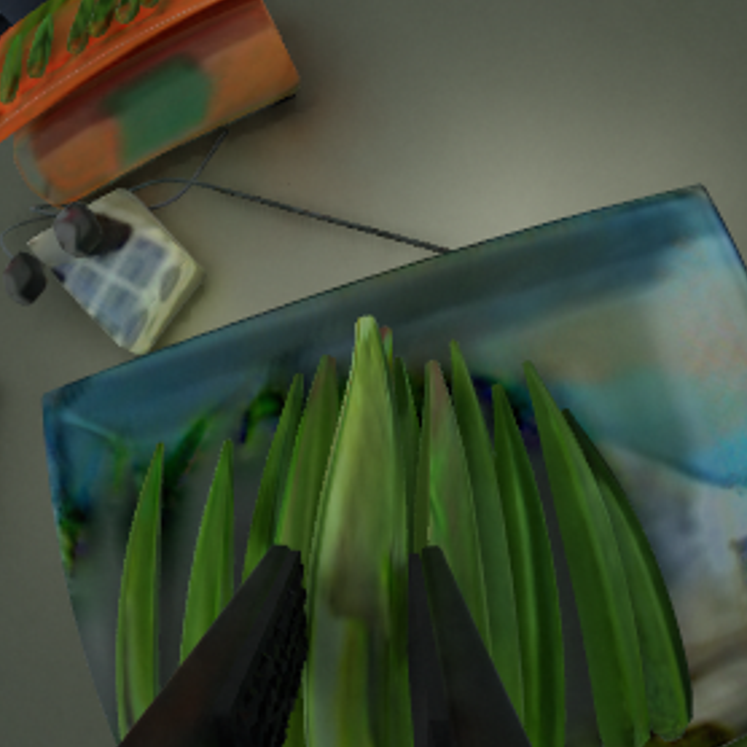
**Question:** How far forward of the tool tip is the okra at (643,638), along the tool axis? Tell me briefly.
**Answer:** Roughly 4.7 centimetres.

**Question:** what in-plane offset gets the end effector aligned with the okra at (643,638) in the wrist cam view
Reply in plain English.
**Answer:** 9.7 centimetres to the right and 5.1 centimetres down to line up with the okra at (643,638).

